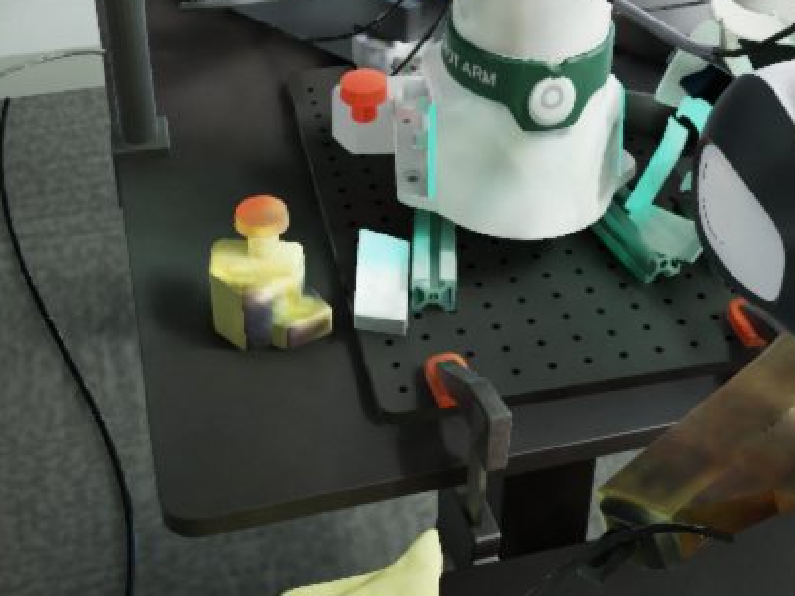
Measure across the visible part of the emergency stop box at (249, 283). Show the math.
Physical size ≈ 7.1 cm
Endpoints: (211, 300), (302, 260)
Size in the image = √((302 − 211)² + (300 − 260)²) = 99 px
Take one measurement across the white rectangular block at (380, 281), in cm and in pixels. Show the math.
Physical size ≈ 3.8 cm
Endpoints: (355, 280), (408, 284)
Size in the image = √((408 − 355)² + (284 − 280)²) = 53 px
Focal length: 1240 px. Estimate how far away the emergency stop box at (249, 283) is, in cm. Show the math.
Distance = focal length × physical size / size in the image = 1240 × 7.1 / 99 = 88.9 cm
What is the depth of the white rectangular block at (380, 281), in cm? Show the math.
Distance = focal length × physical size / size in the image = 1240 × 3.8 / 53 = 88.9 cm
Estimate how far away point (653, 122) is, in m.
1.083
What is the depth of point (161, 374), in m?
0.866
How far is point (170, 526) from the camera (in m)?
0.774
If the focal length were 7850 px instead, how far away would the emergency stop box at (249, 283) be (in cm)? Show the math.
Distance = focal length × physical size / size in the image = 7850 × 7.1 / 99 = 563.0 cm
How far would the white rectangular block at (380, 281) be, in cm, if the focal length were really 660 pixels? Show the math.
Distance = focal length × physical size / size in the image = 660 × 3.8 / 53 = 47.3 cm
